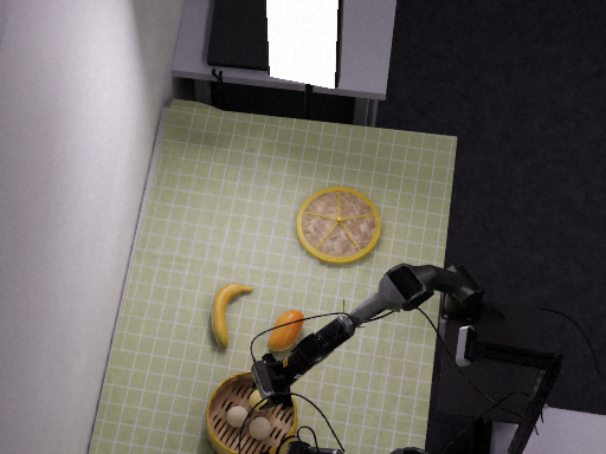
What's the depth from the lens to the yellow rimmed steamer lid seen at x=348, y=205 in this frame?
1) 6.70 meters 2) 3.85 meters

2

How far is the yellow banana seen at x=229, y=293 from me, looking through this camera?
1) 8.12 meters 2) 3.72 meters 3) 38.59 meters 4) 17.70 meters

2

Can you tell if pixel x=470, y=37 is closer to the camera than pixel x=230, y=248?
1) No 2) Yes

1

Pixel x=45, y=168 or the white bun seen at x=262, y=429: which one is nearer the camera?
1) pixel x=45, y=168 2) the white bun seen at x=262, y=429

1

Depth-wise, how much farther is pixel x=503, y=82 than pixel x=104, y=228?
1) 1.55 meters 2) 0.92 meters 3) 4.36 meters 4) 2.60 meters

1

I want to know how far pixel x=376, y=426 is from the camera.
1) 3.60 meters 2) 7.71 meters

1

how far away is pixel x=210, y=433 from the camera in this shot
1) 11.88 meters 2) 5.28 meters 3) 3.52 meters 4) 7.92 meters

3

